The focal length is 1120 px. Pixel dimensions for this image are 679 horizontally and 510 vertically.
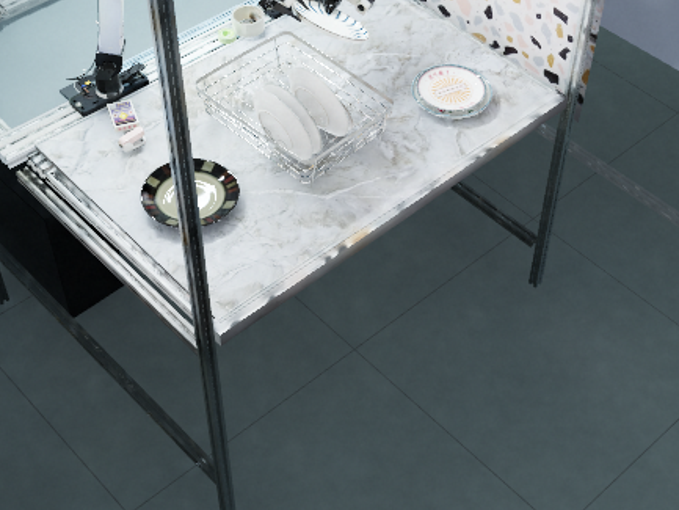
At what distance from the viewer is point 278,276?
2493 millimetres

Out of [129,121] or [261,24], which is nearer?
[129,121]

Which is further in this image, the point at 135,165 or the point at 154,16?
the point at 135,165

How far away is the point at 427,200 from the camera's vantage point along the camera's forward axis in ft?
8.833

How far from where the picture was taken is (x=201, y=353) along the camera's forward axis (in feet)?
7.920

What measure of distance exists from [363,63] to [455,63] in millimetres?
247

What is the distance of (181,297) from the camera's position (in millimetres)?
2469

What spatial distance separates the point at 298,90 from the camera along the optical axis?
269.1 centimetres

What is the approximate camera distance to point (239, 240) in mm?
2560

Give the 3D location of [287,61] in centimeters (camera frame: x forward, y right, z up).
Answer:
(293.8, -13.5, 50.3)

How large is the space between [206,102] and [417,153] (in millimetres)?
559

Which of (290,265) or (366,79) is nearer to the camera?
(290,265)

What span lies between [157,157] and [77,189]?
0.202 metres

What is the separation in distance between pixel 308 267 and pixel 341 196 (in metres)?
0.228

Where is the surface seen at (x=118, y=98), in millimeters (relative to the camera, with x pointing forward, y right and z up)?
(2873, -559, 397)

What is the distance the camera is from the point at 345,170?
271.3cm

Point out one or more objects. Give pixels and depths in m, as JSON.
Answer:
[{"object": "white plate", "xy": [326, 24], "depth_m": 2.712}]

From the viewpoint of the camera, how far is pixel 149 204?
2601 millimetres
